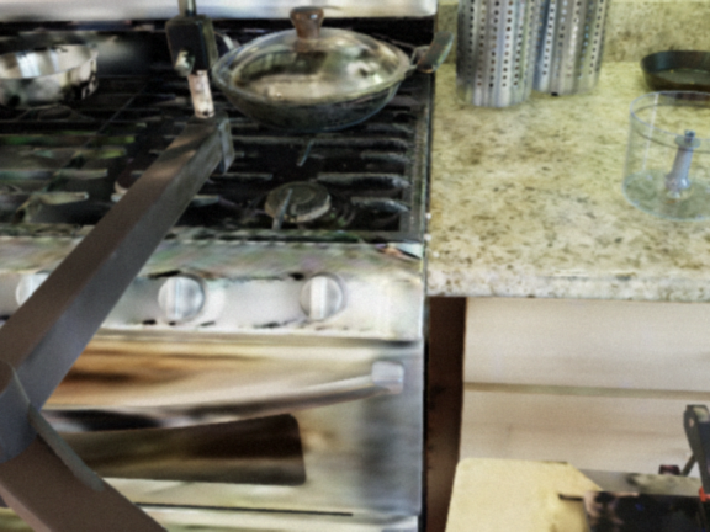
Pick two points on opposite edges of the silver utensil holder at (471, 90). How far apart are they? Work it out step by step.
Actual size ≈ 11.7 cm
Endpoints: (456, 51), (534, 54)
Apparent size = √((534 − 456)² + (54 − 51)²) = 78 px
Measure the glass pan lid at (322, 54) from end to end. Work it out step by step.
Actual size ≈ 26.0 cm
Endpoints: (224, 54), (405, 54)
Apparent size = 405 − 224 = 181 px
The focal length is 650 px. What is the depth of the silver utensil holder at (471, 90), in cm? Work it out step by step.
Distance = focal length × actual size ÷ apparent size = 650 × 11.7 ÷ 78 = 97.5 cm
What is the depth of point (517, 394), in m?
0.775
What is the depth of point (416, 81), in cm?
105.9
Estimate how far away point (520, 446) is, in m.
0.839
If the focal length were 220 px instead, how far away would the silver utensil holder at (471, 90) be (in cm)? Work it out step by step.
Distance = focal length × actual size ÷ apparent size = 220 × 11.7 ÷ 78 = 33.0 cm
